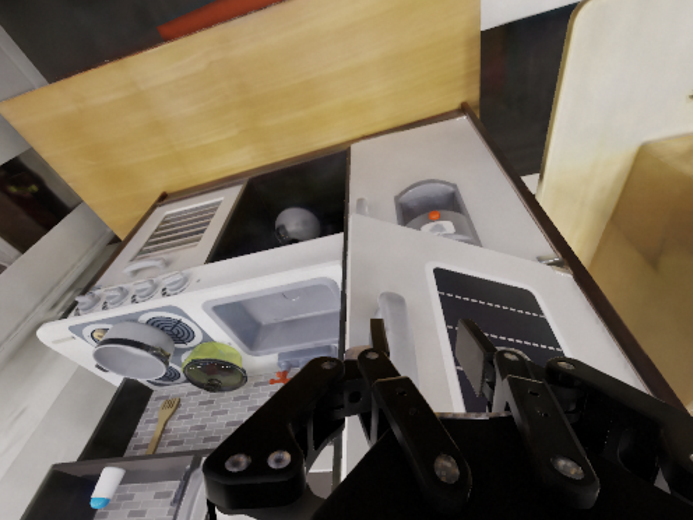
Q: How much distance separates the camera from the grey pot @ (147, 348)? Use m. A rough figure will do.
A: 0.58 meters.
Q: What's the camera depth reading for the dark transparent lid @ (227, 380)? Use m. A rough figure will do.
A: 0.63 meters.
Q: Depth reading at the oven door @ (165, 243)? Use m. A rough figure will do.
A: 0.80 meters.
Q: What depth would a depth sensor at the camera report for the grey toy kettle @ (302, 215)? Use m. A rough figure will do.
A: 0.92 meters.
Q: Could you estimate how far the lime green pot @ (220, 348) is from the camera? Use m. A rough figure will do.
A: 0.64 meters.
Q: Can you tell how far the surface at (35, 262) is from the camera? Use m. A rough figure will do.
A: 0.98 meters.
Q: Farther one, the surface at (577, 309) or the wooden spatula @ (166, 406)?
A: The wooden spatula @ (166, 406).
Q: The sink basin @ (254, 319) from the oven door @ (165, 243), distance? Use m. A rough figure will do.
A: 0.30 meters.
